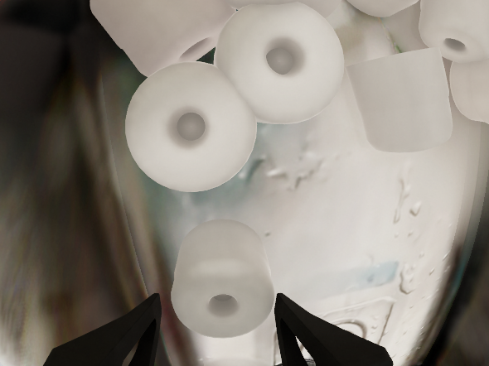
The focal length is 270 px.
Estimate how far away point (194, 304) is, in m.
0.131
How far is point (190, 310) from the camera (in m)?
0.133
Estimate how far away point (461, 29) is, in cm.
8.9
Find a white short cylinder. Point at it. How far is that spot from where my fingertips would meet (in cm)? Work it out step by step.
Where the fingertips would meet: at (218, 303), depth ≈ 13.7 cm
White short cylinder: at (205, 300), depth ≈ 13.1 cm
Forward = object depth - fingertip depth = 13.1 - 13.7 = -0.6 cm
Right of the fingertips ≈ -0.7 cm
Down from the fingertips ≈ -0.4 cm
Total distance = √(forward² + right² + down²) = √((-0.6)² + (-0.7)² + (-0.4)²) = 1.0 cm
